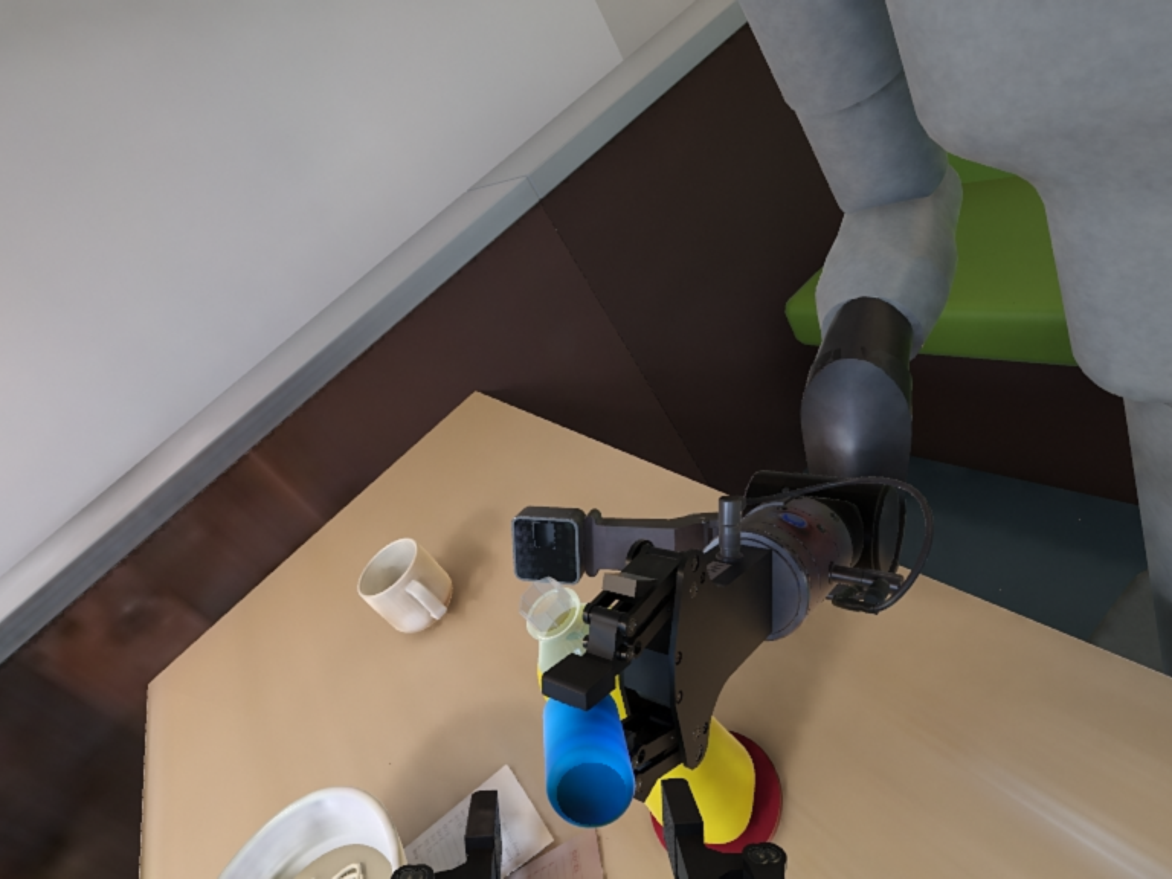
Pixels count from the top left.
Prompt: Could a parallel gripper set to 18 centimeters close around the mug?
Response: yep

